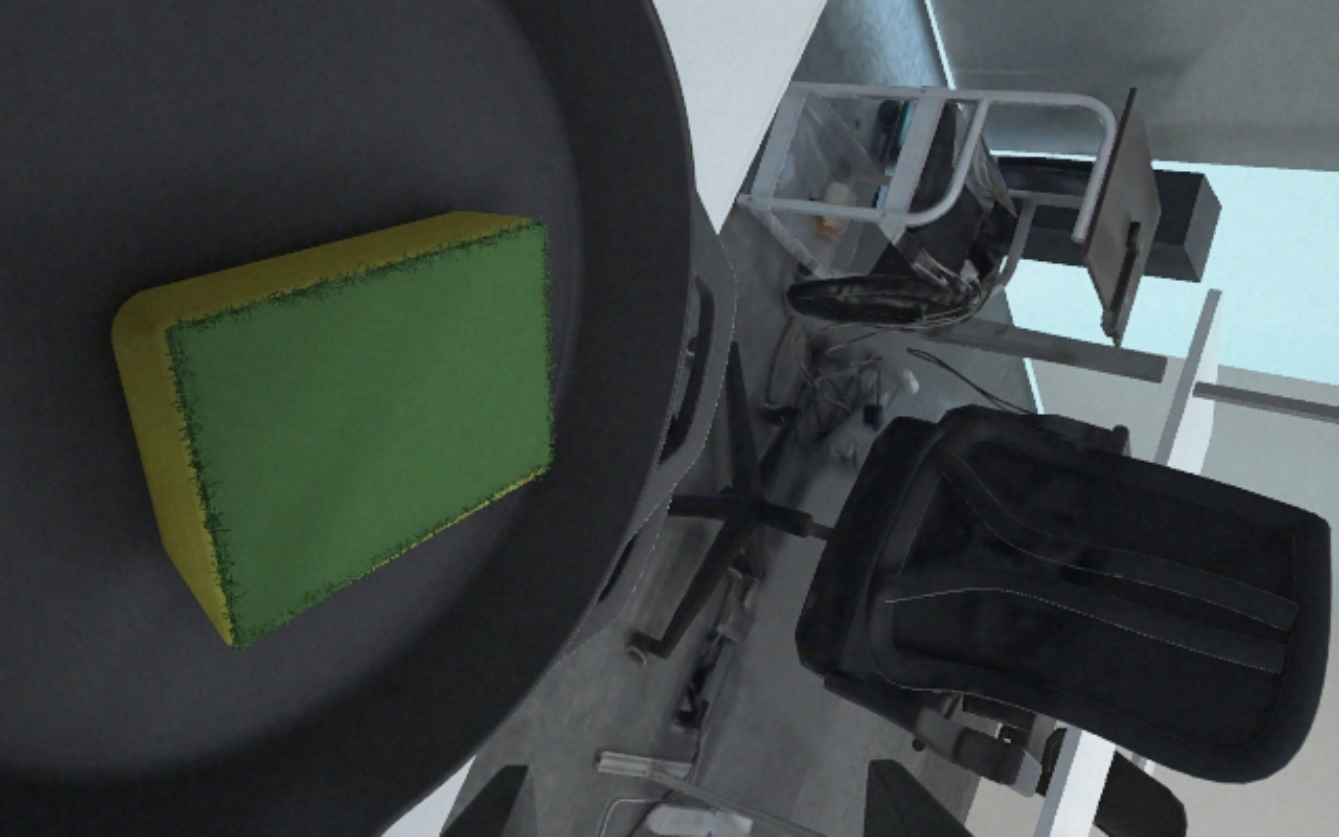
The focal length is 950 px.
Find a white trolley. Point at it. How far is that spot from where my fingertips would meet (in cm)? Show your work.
Where the fingertips would meet: at (700, 805), depth: about 10.5 cm
White trolley: at (816, 168), depth: about 197.6 cm
Forward = object depth - fingertip depth = 197.6 - 10.5 = 187.1 cm
Right of the fingertips: about 30.4 cm
Down from the fingertips: about -56.4 cm
Distance = sqrt(forward^2 + right^2 + down^2) = sqrt(187.1^2 + 30.4^2 + (-56.4)^2) = 197.8 cm
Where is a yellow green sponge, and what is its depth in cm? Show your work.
Position in the image: (386, 448)
Edge pixels: (146, 482), (554, 378)
Size in the image = sqrt((554 - 146)^2 + (482 - 378)^2) = 421 px
True size: about 9.3 cm
Depth = focal length * true size / size in the image = 950 * 9.3 / 421 = 21.0 cm
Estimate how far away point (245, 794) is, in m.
0.21
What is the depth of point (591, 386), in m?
0.28
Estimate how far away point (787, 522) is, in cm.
181.5
